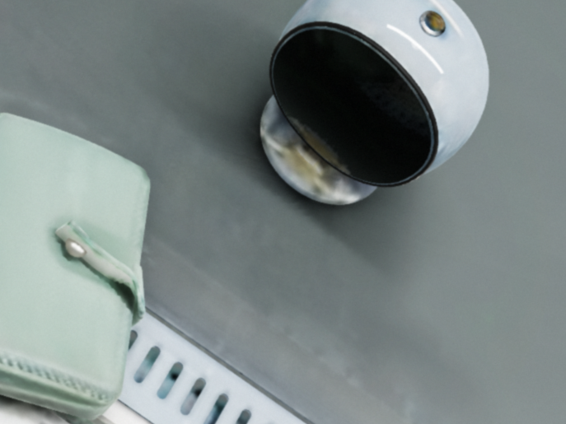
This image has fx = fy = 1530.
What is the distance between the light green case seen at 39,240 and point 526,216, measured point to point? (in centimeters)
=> 25.6
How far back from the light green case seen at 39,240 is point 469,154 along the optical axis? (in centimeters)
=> 15.9
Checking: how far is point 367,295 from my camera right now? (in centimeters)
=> 65.6
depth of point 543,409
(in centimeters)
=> 66.8
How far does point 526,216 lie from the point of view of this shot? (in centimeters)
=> 71.7
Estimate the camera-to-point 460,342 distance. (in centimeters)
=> 66.6
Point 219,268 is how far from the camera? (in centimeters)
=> 63.0
